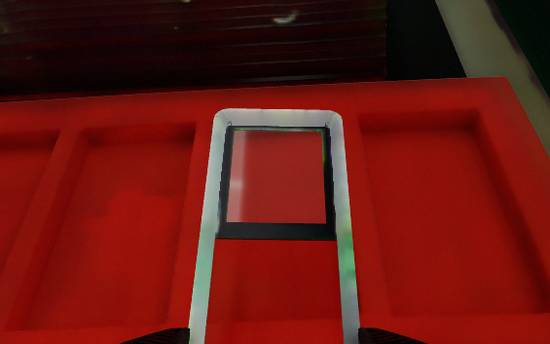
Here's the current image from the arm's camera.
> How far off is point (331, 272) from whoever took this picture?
0.293 meters.
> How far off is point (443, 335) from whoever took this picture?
0.247 meters.
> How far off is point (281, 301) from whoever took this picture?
0.282 meters.
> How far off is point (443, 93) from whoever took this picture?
0.377 meters.
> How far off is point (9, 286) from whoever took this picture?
0.282 meters.
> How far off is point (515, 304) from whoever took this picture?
0.273 meters.
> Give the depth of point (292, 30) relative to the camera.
0.406 meters.
